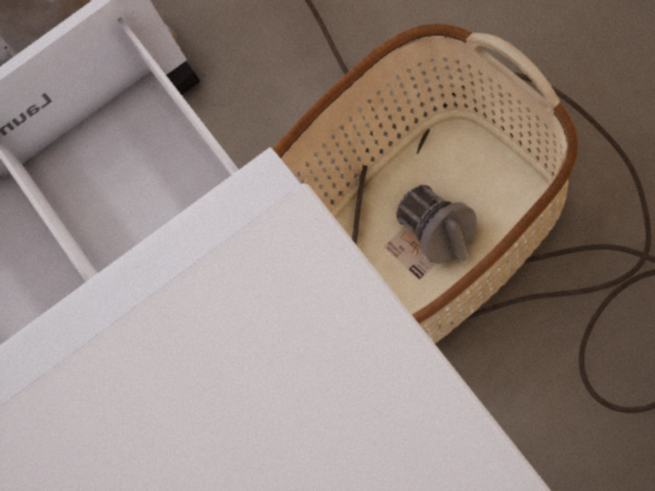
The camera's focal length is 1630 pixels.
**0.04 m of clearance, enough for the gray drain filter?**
nope

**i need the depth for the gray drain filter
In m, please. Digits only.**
1.56

